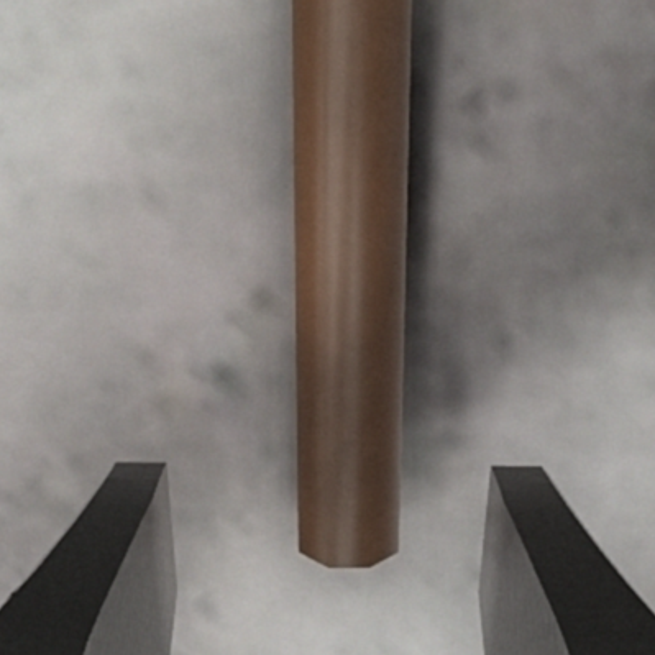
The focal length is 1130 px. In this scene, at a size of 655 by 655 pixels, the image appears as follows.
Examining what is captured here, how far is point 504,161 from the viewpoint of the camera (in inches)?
5.89

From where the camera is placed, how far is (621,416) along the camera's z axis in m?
0.16

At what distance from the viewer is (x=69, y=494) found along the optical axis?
166mm

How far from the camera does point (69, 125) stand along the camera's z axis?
148mm

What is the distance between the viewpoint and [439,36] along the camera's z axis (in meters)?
0.14

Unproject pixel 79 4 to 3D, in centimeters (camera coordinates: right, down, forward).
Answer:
(-3.1, -4.1, 14.3)

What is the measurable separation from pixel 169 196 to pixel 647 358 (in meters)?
0.07

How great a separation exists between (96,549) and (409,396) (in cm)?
6.0

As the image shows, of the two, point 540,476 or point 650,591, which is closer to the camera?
point 540,476

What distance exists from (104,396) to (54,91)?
4.3cm

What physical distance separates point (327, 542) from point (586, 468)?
0.04 metres

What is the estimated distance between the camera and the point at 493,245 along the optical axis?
0.503 ft

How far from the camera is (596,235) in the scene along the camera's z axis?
0.15 metres

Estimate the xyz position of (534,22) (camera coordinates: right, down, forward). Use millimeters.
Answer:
(26, -39, 144)

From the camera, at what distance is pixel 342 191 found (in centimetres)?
13.6

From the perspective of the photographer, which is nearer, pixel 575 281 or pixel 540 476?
pixel 540 476
